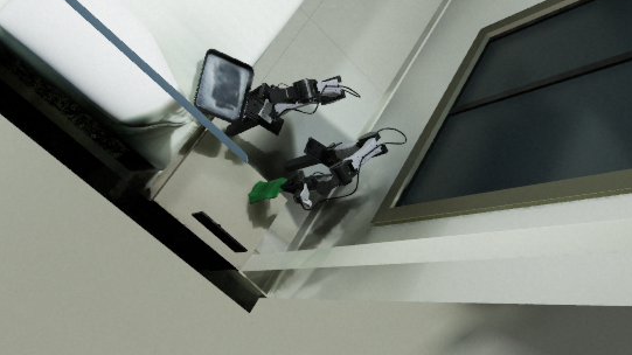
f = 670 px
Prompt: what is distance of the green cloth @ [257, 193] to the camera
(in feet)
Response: 9.0 ft.

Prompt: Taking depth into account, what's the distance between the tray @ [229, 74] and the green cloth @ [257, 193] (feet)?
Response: My estimate is 1.7 ft.

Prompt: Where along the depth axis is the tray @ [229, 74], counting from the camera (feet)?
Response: Maybe 8.3 ft.

